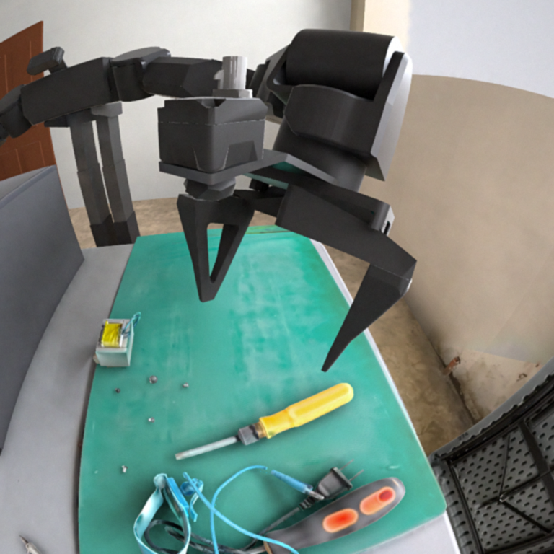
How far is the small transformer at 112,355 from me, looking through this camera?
224 mm

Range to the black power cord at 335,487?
158 mm

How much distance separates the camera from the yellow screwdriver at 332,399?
214 mm

